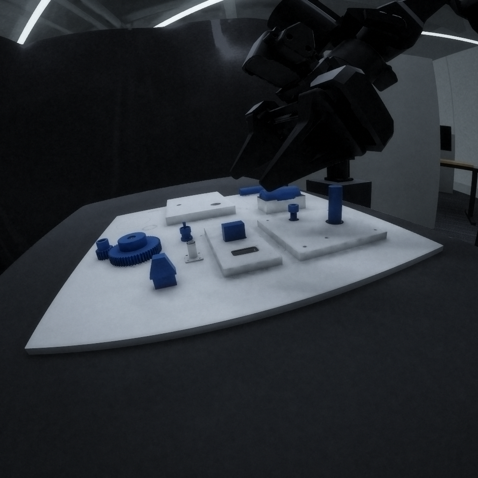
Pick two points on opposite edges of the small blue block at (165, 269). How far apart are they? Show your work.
True size ≈ 2.1 cm
Edge pixels: (149, 273), (175, 267)
Size in the image = √((175 − 149)² + (273 − 267)²) = 27 px
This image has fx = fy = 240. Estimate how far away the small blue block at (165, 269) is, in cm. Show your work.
Distance = focal length × true size ÷ size in the image = 240 × 2.1 ÷ 27 = 18.7 cm
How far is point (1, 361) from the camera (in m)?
0.102
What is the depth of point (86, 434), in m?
0.071
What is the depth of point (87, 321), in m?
0.146
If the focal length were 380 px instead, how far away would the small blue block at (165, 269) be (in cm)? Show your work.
Distance = focal length × true size ÷ size in the image = 380 × 2.1 ÷ 27 = 29.6 cm
